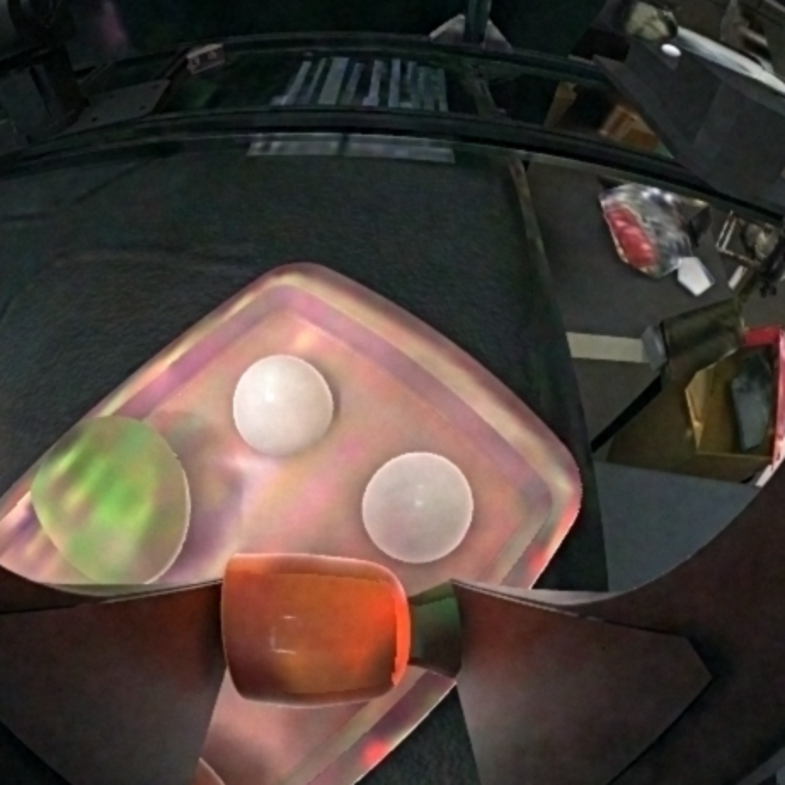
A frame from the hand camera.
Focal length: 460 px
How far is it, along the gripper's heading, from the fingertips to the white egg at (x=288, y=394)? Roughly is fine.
Approx. 5 centimetres.

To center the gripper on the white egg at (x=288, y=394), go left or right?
Going by the photo, left.

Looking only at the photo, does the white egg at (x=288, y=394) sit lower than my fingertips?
No.

